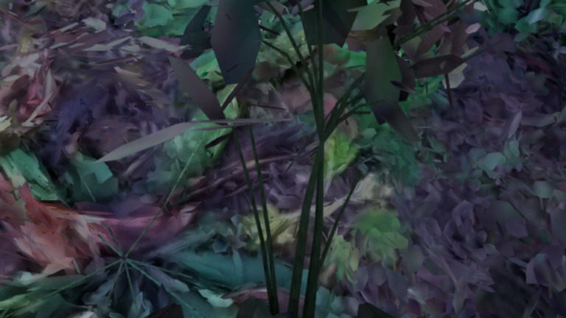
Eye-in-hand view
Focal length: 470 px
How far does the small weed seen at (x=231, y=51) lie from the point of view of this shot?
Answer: 131 millimeters.
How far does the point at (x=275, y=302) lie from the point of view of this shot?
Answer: 120 millimeters.
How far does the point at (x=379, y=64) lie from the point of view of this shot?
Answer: 130 millimeters.
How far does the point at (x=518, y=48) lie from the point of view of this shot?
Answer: 336 millimeters.
